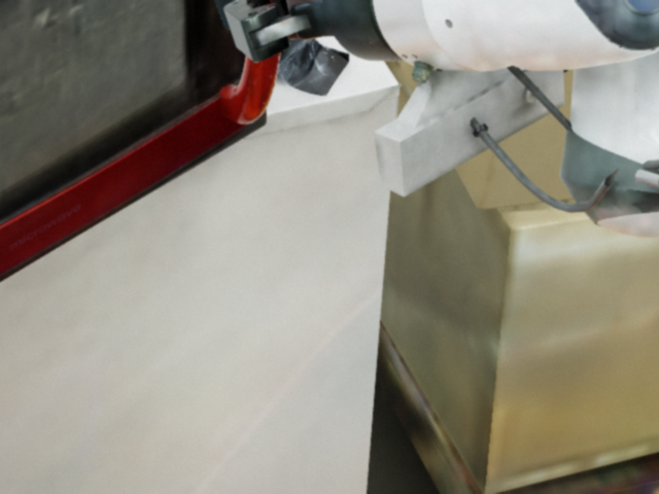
The scene depth at the point at (290, 218) is 2.12m.
From the lens, the point at (342, 261) is about 2.17m away.
Of the point at (369, 266) and the point at (573, 108), the one sitting further away is the point at (369, 266).
From the point at (611, 480) to the point at (290, 218) it is 1.13m.
